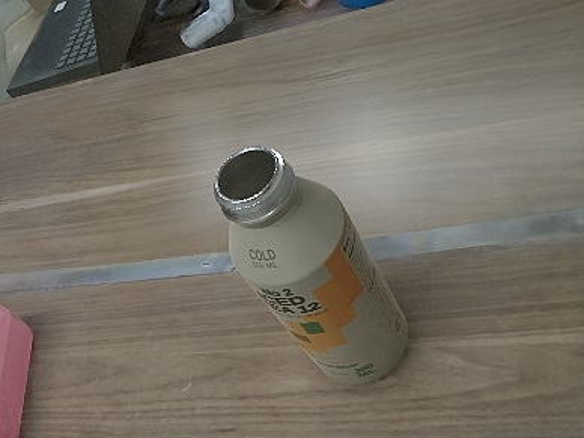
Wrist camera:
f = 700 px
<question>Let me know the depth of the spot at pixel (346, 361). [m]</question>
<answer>0.419</answer>
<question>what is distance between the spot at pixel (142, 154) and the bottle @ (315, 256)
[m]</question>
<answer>0.368</answer>
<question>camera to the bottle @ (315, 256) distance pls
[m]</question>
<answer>0.345</answer>
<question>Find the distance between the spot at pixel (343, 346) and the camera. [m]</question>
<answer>0.404</answer>
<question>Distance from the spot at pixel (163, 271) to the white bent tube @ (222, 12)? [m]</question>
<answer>0.444</answer>
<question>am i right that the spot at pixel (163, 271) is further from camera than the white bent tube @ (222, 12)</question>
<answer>No</answer>
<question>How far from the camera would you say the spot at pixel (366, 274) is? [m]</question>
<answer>0.383</answer>
